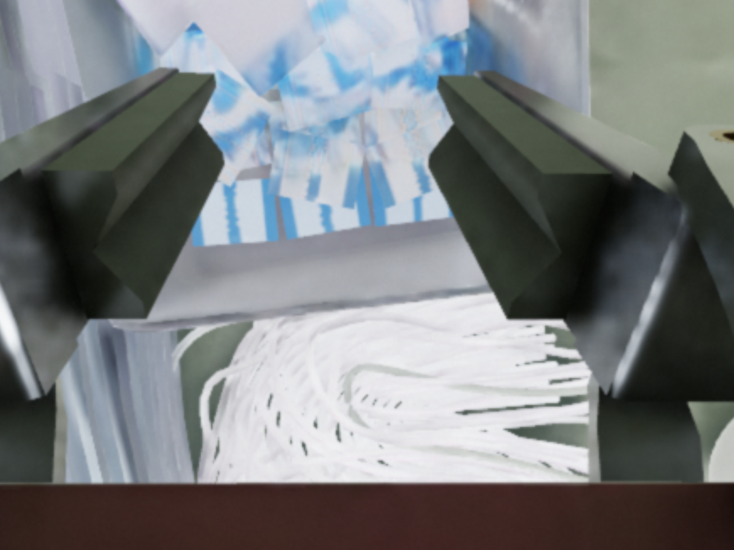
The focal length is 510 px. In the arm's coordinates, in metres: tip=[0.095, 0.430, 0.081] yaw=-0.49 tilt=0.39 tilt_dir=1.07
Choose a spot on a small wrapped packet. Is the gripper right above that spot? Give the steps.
Small wrapped packet: at (414, 66)
Where the gripper would land: (325, 149)
Error right in the picture ≈ 0.029 m
Error up in the picture ≈ 0.026 m
Picture right, in the arm's axes = (cos(yaw), sin(yaw)) = (cos(-0.49), sin(-0.49)) = (0.882, -0.471)
Picture up, in the arm's axes = (-sin(yaw), cos(yaw)) = (0.471, 0.882)
Move = error right * picture right + error up * picture up = 0.029 * (0.882, -0.471) + 0.026 * (0.471, 0.882) = (0.038, 0.009) m
Target = tip + move = (0.095, 0.430) + (0.038, 0.009) = (0.133, 0.439) m
Length of the move = sqrt(0.038^2 + 0.009^2) = 0.039 m
Lined up (within 0.02 m)? 0.039 >= 0.02, so no
